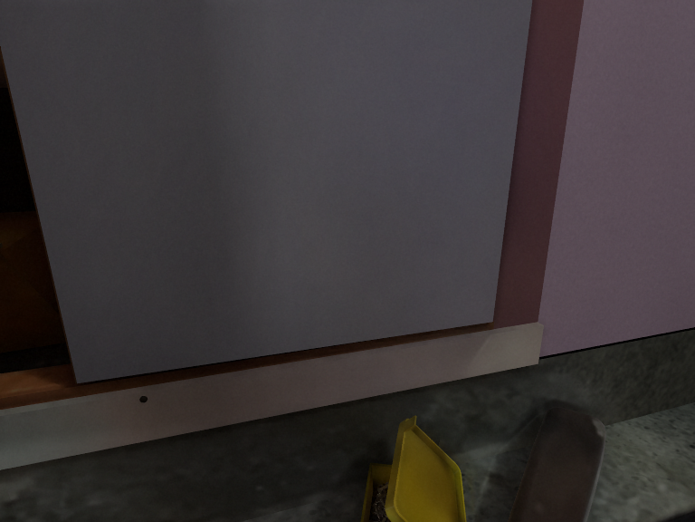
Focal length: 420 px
closer one? the spot at column 154, row 3 / the brown elongated block at pixel column 561, row 457
[1] the spot at column 154, row 3
[2] the brown elongated block at pixel column 561, row 457
1
Give me the range from the camera to the spot at column 65, row 515.
[1] 18 cm
[2] 33 cm
[3] 10 cm
2
Please give distance of the brown elongated block at pixel column 561, row 457 from the spot at column 154, row 3.
[1] 47 cm
[2] 5 cm
[3] 11 cm
[4] 23 cm
1
